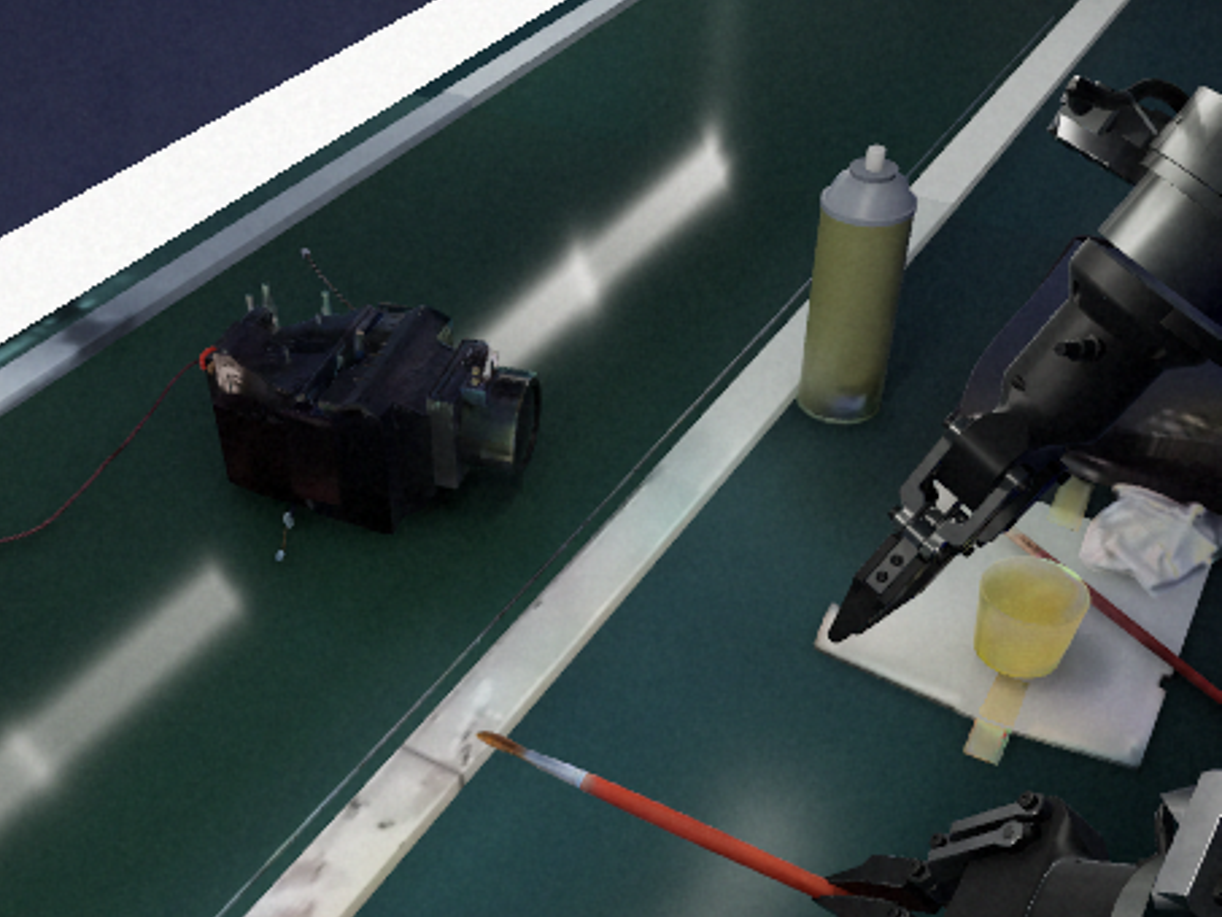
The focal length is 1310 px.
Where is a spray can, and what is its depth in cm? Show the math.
Position in the image: (845, 241)
Edge pixels: (841, 422), (875, 145)
Span in the image = √((875 − 841)² + (422 − 145)²) = 279 px
Actual span ≈ 19.7 cm
Distance = focal length × actual span ÷ span in the image = 1310 × 19.7 ÷ 279 = 92.5 cm
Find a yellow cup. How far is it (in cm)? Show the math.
Position in the image: (1021, 635)
Edge pixels: (1024, 676), (1038, 558)
Span in the image = √((1038 − 1024)² + (676 − 558)²) = 119 px
Actual span ≈ 7.3 cm
Distance = focal length × actual span ÷ span in the image = 1310 × 7.3 ÷ 119 = 80.4 cm
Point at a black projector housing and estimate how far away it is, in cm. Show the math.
Position in the image: (400, 422)
Edge pixels: (199, 356), (530, 458)
Span in the image = √((530 − 199)² + (458 − 356)²) = 346 px
Actual span ≈ 23.9 cm
Distance = focal length × actual span ÷ span in the image = 1310 × 23.9 ÷ 346 = 90.5 cm
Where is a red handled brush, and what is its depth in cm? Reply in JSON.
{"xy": [767, 861], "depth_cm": 56.1}
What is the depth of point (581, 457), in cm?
96.0
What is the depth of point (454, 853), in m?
0.71
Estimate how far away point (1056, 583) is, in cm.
78.4
